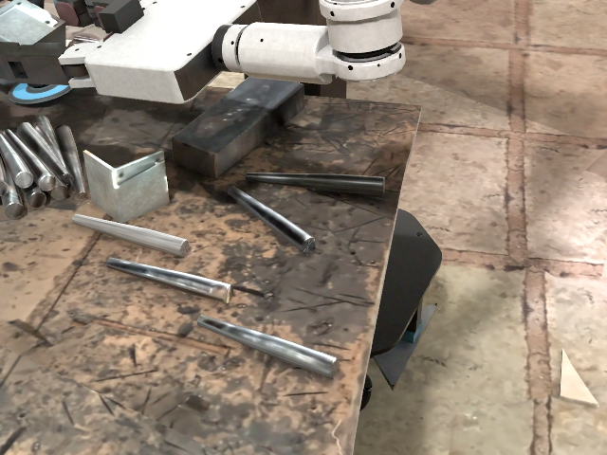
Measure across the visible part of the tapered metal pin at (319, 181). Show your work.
True size ≈ 17.5 cm
Edges: (245, 176), (384, 186)
Apparent size = √((384 − 245)² + (186 − 176)²) = 139 px
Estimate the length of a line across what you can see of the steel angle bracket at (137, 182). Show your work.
True size ≈ 9.5 cm
Edges: (89, 188), (166, 179)
Apparent size = √((166 − 89)² + (188 − 179)²) = 78 px
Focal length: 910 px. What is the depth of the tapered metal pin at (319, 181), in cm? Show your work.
Depth = focal length × true size ÷ apparent size = 910 × 17.5 ÷ 139 = 114.6 cm
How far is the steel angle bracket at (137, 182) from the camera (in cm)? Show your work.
Depth = focal length × true size ÷ apparent size = 910 × 9.5 ÷ 78 = 110.8 cm
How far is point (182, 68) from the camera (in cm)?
86.6
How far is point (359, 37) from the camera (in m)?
0.79
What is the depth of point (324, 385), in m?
0.87
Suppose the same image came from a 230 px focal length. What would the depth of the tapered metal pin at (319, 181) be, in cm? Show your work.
Depth = focal length × true size ÷ apparent size = 230 × 17.5 ÷ 139 = 29.0 cm
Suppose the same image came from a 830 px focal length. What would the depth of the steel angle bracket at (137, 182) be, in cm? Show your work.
Depth = focal length × true size ÷ apparent size = 830 × 9.5 ÷ 78 = 101.1 cm
